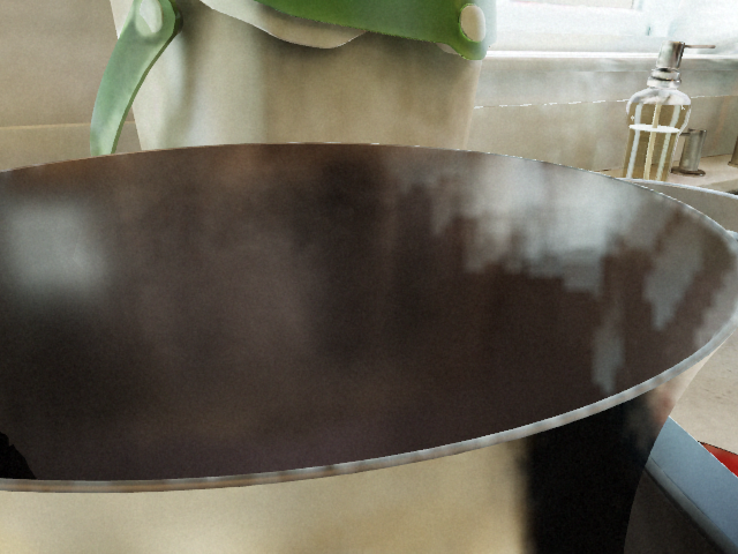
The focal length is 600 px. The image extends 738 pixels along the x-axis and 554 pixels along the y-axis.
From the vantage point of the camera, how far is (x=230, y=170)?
86mm

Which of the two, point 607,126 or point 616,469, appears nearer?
point 616,469

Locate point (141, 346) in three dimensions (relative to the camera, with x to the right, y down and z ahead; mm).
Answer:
(-32, 10, 83)

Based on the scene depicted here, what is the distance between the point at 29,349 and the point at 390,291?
0.158ft

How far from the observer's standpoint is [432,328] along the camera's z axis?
8.9cm

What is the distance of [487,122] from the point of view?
777 millimetres

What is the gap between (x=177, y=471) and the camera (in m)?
0.10

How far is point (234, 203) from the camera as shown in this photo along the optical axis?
0.284 ft

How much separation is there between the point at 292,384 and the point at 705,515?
64 millimetres

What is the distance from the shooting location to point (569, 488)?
1.13 inches

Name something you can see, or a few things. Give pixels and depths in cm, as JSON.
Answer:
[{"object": "soap dispenser", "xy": [657, 141], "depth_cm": 76.5}]

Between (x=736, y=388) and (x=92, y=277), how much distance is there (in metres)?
0.39

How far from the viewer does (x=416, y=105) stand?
1.069ft

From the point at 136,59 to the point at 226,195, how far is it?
0.746 feet

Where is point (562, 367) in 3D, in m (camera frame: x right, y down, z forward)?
(0.023, 0.011, 0.071)

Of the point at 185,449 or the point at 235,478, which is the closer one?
the point at 235,478

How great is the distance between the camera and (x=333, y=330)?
0.310 ft

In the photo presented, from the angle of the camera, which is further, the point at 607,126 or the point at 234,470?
the point at 607,126
